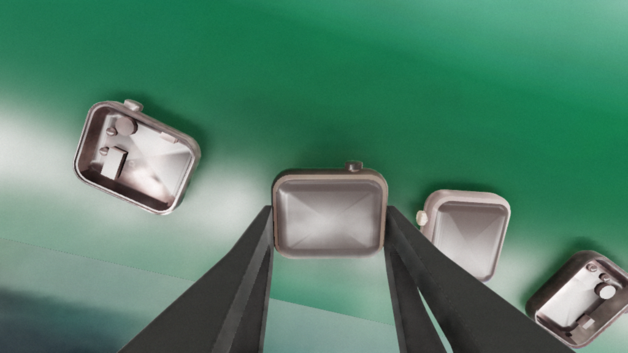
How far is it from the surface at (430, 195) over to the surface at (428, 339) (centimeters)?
6 centimeters
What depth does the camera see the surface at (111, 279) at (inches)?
6 inches
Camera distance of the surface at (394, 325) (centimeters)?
16 centimeters
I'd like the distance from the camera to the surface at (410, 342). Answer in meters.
0.10 meters
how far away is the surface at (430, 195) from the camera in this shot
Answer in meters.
0.14 meters
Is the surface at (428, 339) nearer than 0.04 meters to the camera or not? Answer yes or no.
no
